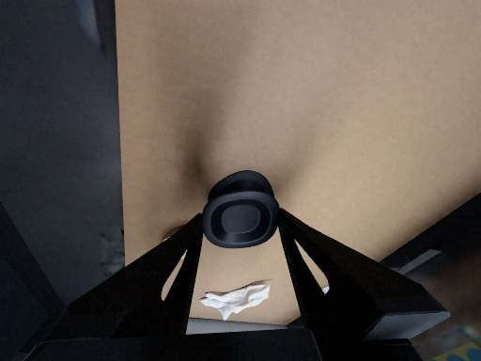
- Robot, how far forward along the approach axis is the loose white glove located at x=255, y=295 from your fingertips?
(A) 2.2 centimetres
(B) 1.1 centimetres
- (B) 1.1 centimetres
- The loose white glove, relative to the gripper: left side or right side?
(A) left
(B) right
- (B) right
- The loose white glove: how far above or below the gripper axis, as the wrist camera sees it?
(A) up 17.2 centimetres
(B) down 17.2 centimetres
- (B) down 17.2 centimetres
